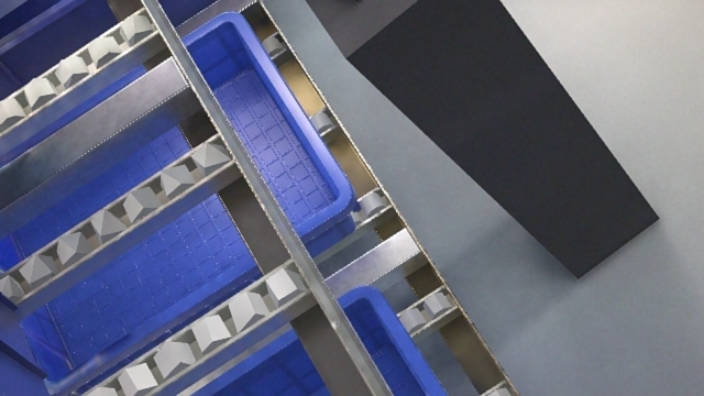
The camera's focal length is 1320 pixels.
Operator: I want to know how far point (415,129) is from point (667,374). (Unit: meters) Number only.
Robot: 0.54
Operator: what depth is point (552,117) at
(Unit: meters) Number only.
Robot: 1.45
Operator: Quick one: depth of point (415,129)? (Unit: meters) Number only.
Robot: 2.03
